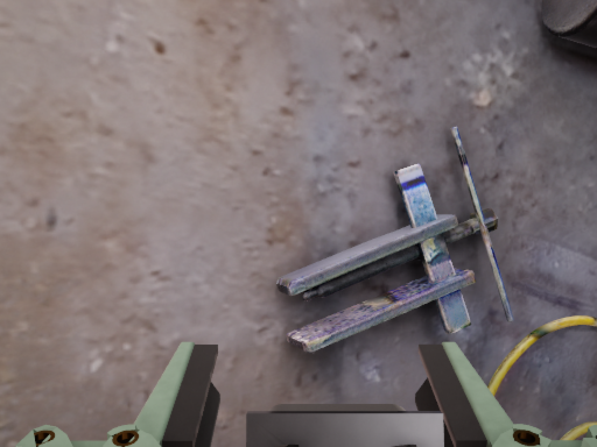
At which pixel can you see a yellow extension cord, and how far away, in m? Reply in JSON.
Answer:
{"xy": [547, 330], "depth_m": 0.387}

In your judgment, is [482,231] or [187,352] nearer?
[187,352]

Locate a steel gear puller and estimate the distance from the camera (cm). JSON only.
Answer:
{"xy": [386, 253], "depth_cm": 31.7}

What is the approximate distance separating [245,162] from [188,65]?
0.054 m

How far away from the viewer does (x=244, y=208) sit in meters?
0.310

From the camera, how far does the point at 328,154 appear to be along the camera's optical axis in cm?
32.5

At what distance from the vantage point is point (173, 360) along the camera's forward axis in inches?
7.27

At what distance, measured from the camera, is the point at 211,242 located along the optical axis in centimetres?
30.5

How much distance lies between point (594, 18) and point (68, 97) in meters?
0.276

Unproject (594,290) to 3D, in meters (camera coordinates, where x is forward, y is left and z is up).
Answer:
(0.408, -0.198, -0.045)

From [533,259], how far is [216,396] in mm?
259

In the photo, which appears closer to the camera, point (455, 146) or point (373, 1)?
point (373, 1)

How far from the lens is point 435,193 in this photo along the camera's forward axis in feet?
1.158

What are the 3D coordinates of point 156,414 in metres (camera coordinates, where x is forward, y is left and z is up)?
(0.158, 0.037, -0.050)

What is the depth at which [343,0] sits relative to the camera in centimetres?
32.0

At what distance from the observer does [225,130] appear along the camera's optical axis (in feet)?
0.992

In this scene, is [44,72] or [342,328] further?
[342,328]

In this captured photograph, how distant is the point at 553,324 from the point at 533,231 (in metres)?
0.062

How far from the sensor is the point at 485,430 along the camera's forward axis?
15.2 centimetres
